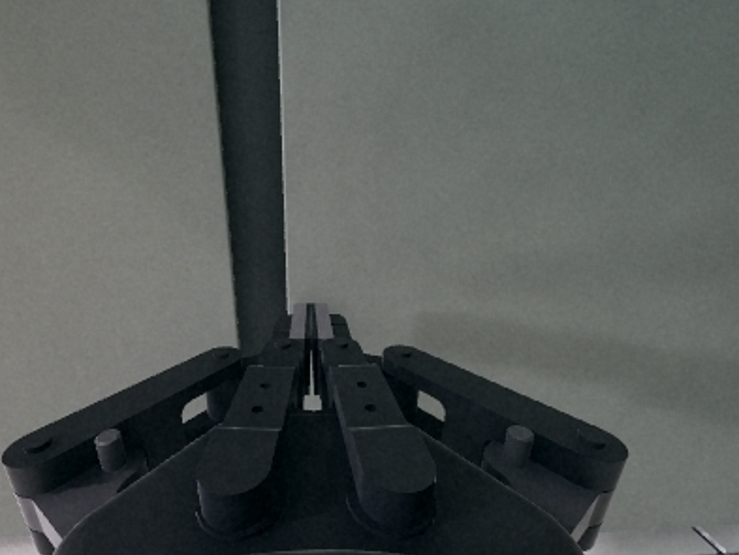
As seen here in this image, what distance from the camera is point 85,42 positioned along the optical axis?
14.7 centimetres

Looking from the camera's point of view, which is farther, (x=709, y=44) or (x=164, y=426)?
(x=709, y=44)

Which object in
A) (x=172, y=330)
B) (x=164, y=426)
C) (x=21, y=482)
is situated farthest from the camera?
(x=172, y=330)

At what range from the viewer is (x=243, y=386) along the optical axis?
8.1 cm

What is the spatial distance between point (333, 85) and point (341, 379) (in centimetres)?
11.8

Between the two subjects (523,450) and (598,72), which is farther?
(598,72)

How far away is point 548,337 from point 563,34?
0.131 metres

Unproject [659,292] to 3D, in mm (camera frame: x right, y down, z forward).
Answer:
(138, 11, 217)

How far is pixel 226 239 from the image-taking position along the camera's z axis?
18.2cm

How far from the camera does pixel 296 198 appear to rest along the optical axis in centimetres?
16.1

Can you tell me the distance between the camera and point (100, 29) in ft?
0.484

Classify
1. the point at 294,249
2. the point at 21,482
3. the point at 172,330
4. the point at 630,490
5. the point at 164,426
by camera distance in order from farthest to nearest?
the point at 630,490 > the point at 172,330 > the point at 294,249 > the point at 164,426 > the point at 21,482

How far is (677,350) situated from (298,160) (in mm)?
223

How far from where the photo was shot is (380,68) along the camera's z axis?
15.6 cm

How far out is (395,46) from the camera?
15.5cm

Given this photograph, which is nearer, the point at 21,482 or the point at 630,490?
the point at 21,482

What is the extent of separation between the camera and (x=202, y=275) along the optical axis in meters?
0.184

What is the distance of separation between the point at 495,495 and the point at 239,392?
0.053m

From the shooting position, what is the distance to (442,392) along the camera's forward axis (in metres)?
0.098

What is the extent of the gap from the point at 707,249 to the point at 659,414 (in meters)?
0.097

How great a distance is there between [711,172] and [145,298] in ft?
0.889

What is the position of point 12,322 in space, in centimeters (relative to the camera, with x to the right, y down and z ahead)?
(-18.9, 2.4, 16.6)

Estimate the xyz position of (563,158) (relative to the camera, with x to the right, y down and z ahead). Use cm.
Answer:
(7.7, -4.8, 18.4)
